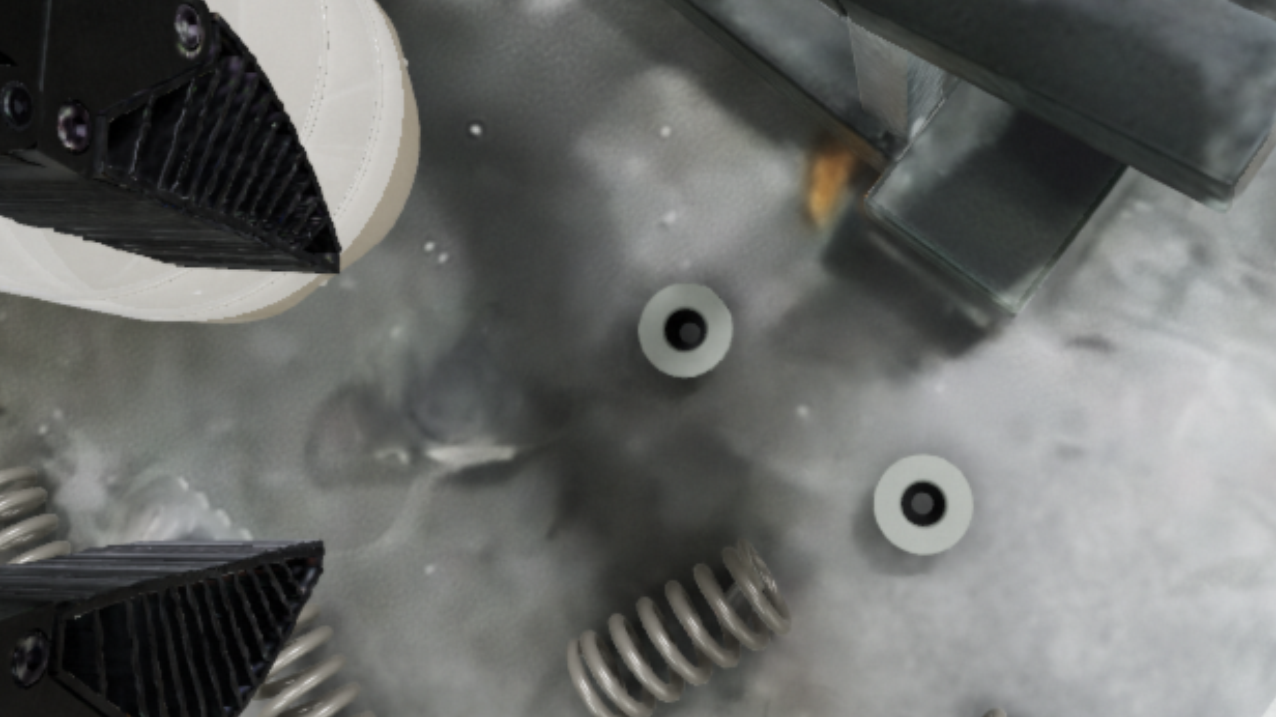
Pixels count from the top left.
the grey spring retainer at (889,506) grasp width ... 25 millimeters
